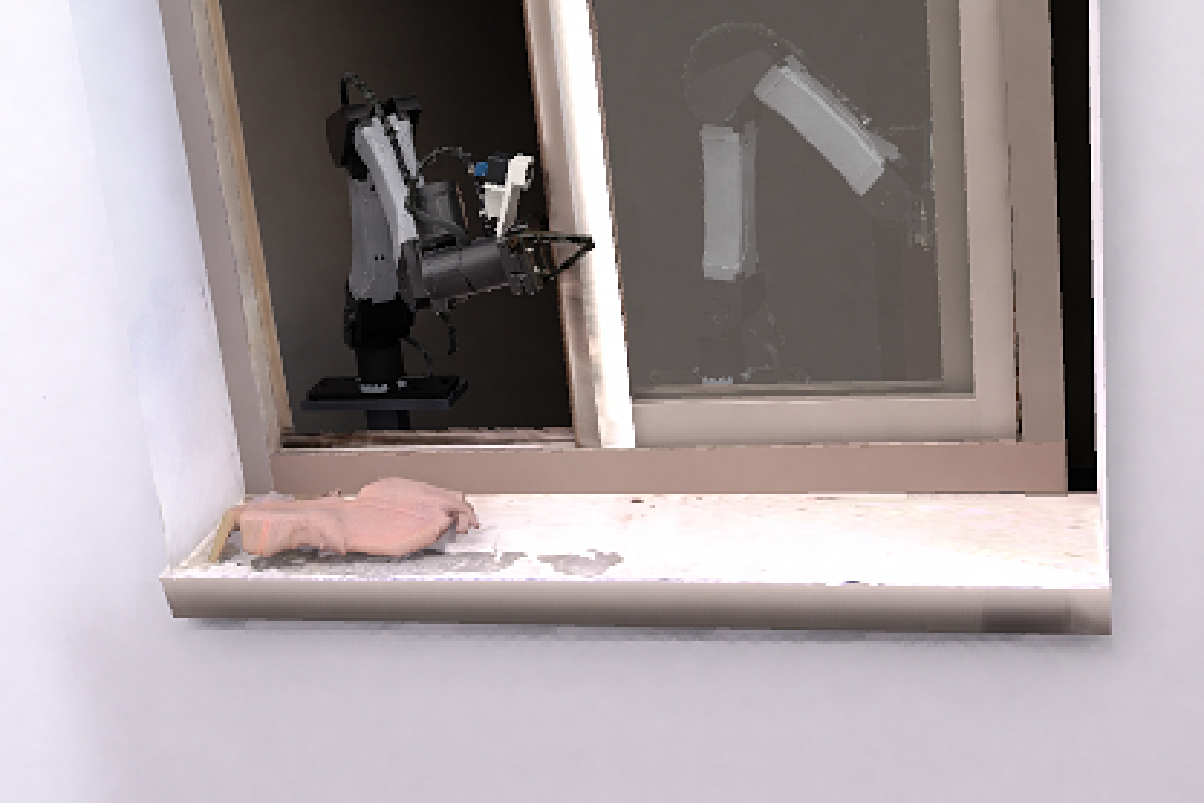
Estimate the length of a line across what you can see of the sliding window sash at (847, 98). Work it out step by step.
Physical size ≈ 44.4 cm
Endpoints: (563, 111), (1007, 91)
Size in the image = √((1007 - 563)² + (111 - 91)²) = 444 px
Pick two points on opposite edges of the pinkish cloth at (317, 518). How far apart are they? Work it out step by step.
Physical size ≈ 27.2 cm
Endpoints: (222, 522), (475, 514)
Size in the image = √((475 - 222)² + (522 - 514)²) = 253 px
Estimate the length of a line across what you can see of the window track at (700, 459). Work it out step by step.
Physical size ≈ 87.1 cm
Endpoints: (271, 467), (1062, 453)
Size in the image = √((1062 - 271)² + (467 - 453)²) = 791 px
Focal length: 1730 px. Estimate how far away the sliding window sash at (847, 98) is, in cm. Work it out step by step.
Distance = focal length · physical size / size in the image = 1730 · 44.4 / 444 = 173.0 cm
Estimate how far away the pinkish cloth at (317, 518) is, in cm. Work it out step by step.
Distance = focal length · physical size / size in the image = 1730 · 27.2 / 253 = 186.0 cm
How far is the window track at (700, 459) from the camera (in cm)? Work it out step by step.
Distance = focal length · physical size / size in the image = 1730 · 87.1 / 791 = 190.5 cm
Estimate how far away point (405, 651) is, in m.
1.82
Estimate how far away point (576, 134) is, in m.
1.79
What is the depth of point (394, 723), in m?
1.85
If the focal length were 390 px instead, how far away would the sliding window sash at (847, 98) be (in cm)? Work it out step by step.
Distance = focal length · physical size / size in the image = 390 · 44.4 / 444 = 39.0 cm
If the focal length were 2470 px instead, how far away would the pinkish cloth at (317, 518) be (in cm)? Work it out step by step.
Distance = focal length · physical size / size in the image = 2470 · 27.2 / 253 = 265.5 cm
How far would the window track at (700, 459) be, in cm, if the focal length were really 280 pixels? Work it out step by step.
Distance = focal length · physical size / size in the image = 280 · 87.1 / 791 = 30.8 cm
